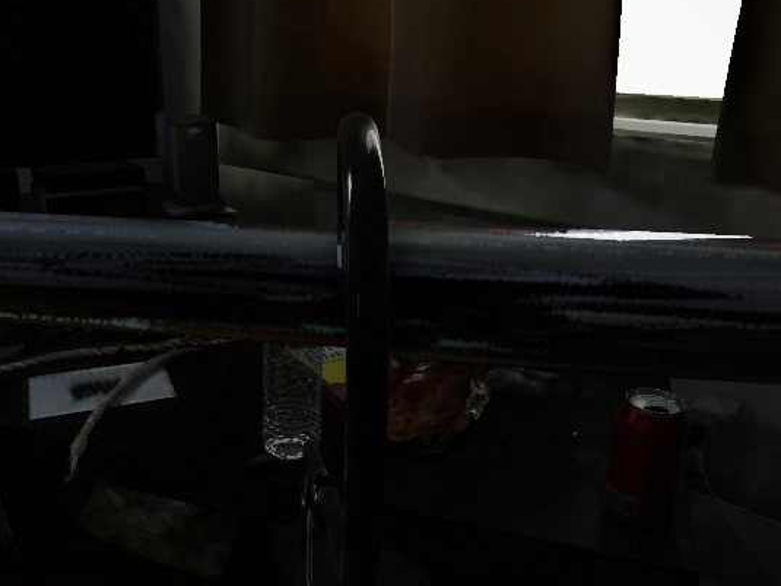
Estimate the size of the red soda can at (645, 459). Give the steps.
True size ≈ 13.5 cm
Edges: (635, 525), (657, 388)
Size in pixels = √((657 − 635)² + (525 − 388)²) = 139 px
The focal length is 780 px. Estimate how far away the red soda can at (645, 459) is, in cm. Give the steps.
Distance = focal length × true size ÷ size in pixels = 780 × 13.5 ÷ 139 = 75.8 cm
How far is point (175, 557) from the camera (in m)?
1.05
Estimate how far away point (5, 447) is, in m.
0.93
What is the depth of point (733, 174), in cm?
103.9
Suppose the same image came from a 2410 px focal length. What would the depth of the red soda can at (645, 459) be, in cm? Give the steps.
Distance = focal length × true size ÷ size in pixels = 2410 × 13.5 ÷ 139 = 234.1 cm
